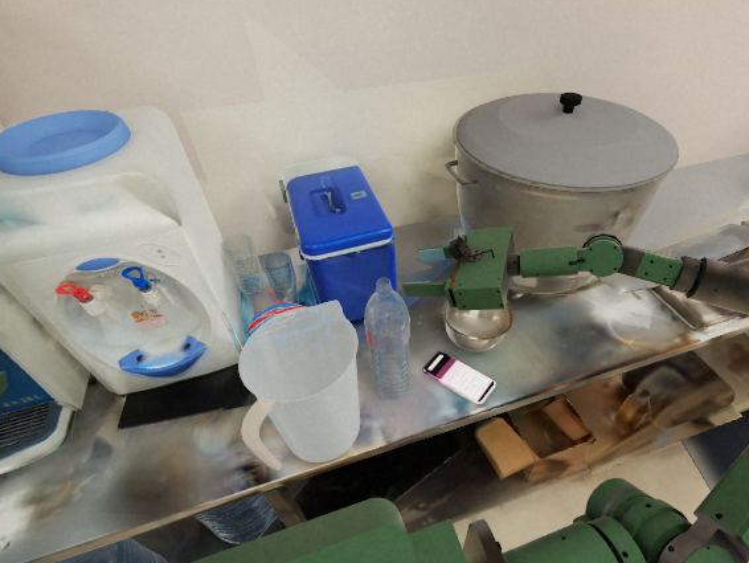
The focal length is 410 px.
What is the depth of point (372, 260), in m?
0.955
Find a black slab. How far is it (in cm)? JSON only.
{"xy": [197, 402], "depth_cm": 93.9}
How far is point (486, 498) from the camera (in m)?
1.449
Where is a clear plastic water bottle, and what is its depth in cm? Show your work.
Location: (392, 363)
Opposite edges: (366, 339), (410, 335)
Apparent span = sqrt((410 - 366)**2 + (339 - 335)**2) = 44 px
Real span ~ 8.6 cm
Depth = focal length * real span / apparent span = 410 * 8.6 / 44 = 80.1 cm
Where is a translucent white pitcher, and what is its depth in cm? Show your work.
Location: (289, 351)
Opposite edges: (296, 308), (302, 459)
Apparent span = sqrt((302 - 296)**2 + (459 - 308)**2) = 151 px
Real span ~ 30.0 cm
Depth = focal length * real span / apparent span = 410 * 30.0 / 151 = 81.5 cm
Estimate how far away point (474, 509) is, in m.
1.425
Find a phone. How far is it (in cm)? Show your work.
Location: (466, 383)
Opposite edges: (430, 359), (488, 394)
Apparent span = sqrt((488 - 430)**2 + (394 - 359)**2) = 68 px
Real span ~ 16.0 cm
Depth = focal length * real span / apparent span = 410 * 16.0 / 68 = 96.5 cm
